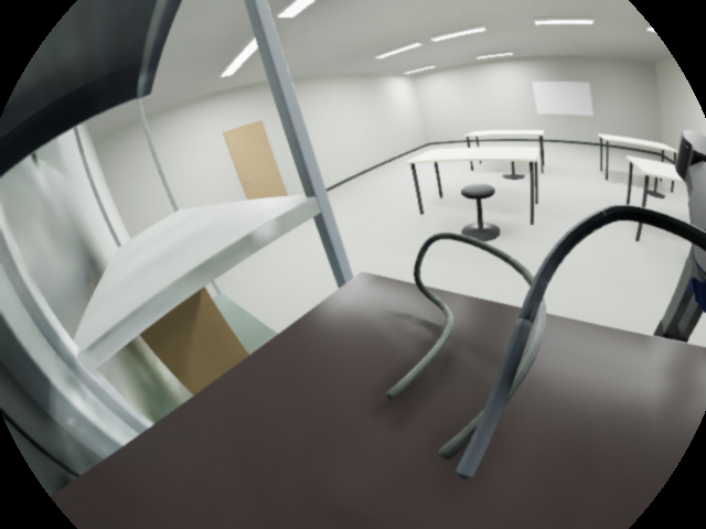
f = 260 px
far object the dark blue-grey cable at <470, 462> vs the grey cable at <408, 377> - The grey cable.
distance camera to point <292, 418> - 11.0 cm.
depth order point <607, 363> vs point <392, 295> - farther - Point <392, 295>.
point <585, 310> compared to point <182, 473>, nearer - Point <182, 473>.
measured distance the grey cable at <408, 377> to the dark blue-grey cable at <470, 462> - 6.7 cm.
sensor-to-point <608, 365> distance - 8.0 cm.
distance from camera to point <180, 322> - 57.8 cm.
